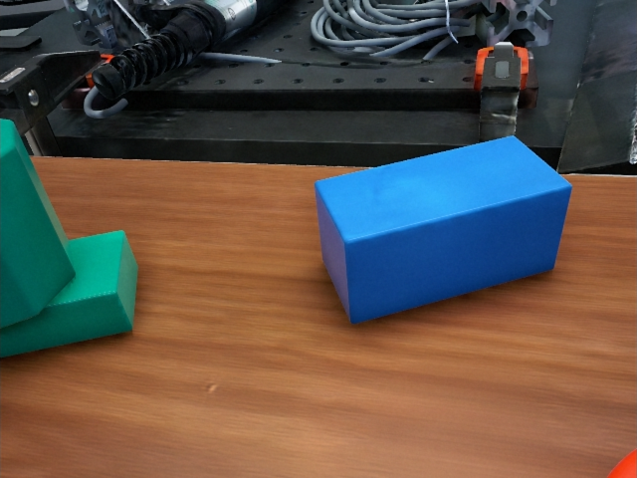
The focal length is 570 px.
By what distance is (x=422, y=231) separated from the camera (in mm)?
137

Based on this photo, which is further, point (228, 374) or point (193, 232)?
point (193, 232)

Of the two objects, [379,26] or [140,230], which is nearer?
[140,230]

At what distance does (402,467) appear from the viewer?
0.391ft

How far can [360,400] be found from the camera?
0.436 feet

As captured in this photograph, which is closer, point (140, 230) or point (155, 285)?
point (155, 285)

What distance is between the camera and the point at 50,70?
0.345 m

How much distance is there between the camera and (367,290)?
144 mm

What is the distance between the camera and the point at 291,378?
140 mm

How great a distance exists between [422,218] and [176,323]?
2.89 inches

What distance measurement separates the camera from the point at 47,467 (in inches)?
5.02

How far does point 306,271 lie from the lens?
0.170m

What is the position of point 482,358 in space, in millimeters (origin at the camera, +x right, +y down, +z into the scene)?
(40, 29, 139)

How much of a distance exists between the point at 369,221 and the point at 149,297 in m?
0.072

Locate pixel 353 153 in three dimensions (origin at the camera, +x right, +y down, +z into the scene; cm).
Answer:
(1.9, -4.7, 31.5)

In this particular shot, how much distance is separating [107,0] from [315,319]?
0.356 metres

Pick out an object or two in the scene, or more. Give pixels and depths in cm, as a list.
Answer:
- coiled grey cable [439, 26]: 35.4 cm
- green block [106, 310]: 15.1 cm
